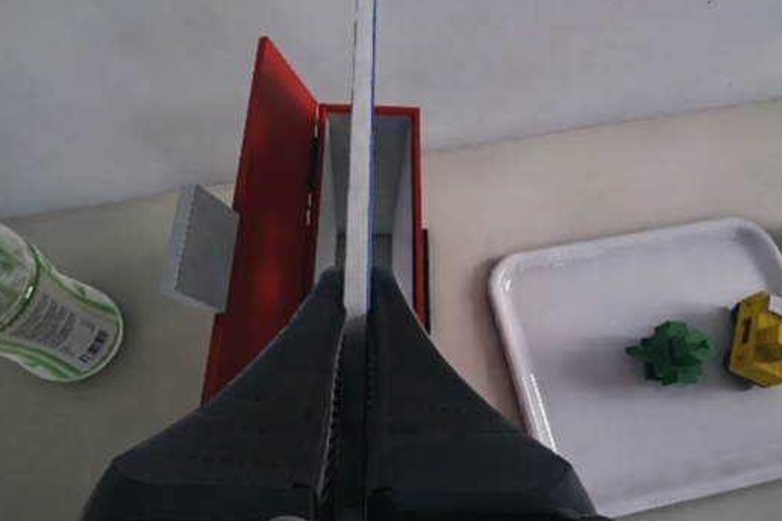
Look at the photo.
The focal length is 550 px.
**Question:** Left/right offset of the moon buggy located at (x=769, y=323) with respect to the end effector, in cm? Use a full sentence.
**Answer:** Centering the tool tip on the moon buggy located at (x=769, y=323) calls for a sideways translation of 30.1 cm right.

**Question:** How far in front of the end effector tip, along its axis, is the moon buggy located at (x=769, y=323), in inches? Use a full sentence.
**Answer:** For the fingertips to be even with the moon buggy located at (x=769, y=323), the arm must advance 9.0 in.

